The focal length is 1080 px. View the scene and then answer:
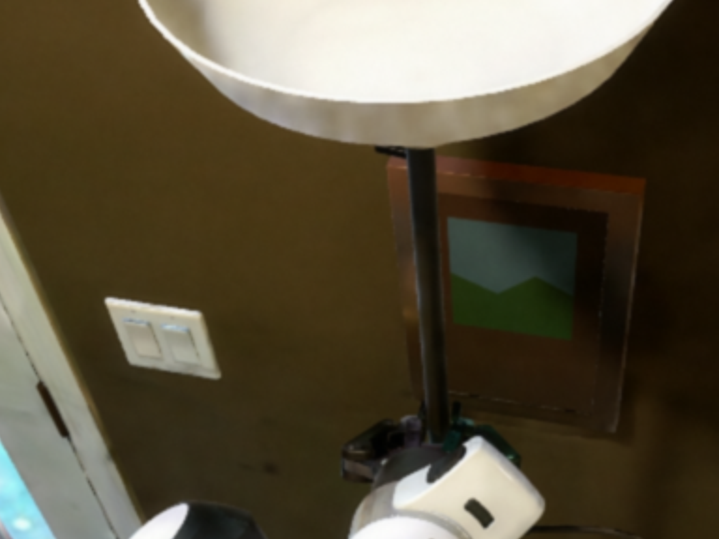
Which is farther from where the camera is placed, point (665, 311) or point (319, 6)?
point (665, 311)

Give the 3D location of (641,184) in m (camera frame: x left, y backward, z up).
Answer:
(-0.230, -0.863, 0.069)

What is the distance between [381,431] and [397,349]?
0.31 m

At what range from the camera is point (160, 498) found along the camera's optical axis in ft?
4.99

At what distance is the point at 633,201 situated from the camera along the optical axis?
861 mm

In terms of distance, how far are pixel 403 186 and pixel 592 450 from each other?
41.5cm

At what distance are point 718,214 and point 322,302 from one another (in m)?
0.41

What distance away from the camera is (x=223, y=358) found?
1.23 m

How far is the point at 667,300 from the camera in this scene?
96.2cm

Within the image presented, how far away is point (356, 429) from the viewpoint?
4.131 ft

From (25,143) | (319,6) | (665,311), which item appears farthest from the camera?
(25,143)

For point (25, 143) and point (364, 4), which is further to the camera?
point (25, 143)

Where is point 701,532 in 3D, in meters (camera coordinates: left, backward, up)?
(-0.390, -1.212, -0.300)

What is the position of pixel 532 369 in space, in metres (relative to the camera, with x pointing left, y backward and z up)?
(-0.171, -1.056, -0.099)

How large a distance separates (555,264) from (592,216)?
0.07m

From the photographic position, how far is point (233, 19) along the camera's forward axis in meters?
0.61

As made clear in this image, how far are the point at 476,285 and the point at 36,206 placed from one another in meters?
0.46

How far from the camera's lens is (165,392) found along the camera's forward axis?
131.7cm

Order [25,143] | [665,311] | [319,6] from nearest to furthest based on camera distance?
[319,6]
[665,311]
[25,143]

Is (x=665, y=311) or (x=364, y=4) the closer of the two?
(x=364, y=4)

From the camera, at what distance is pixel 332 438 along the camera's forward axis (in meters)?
1.29

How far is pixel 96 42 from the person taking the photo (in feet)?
3.08

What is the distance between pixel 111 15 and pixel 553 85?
0.55 m
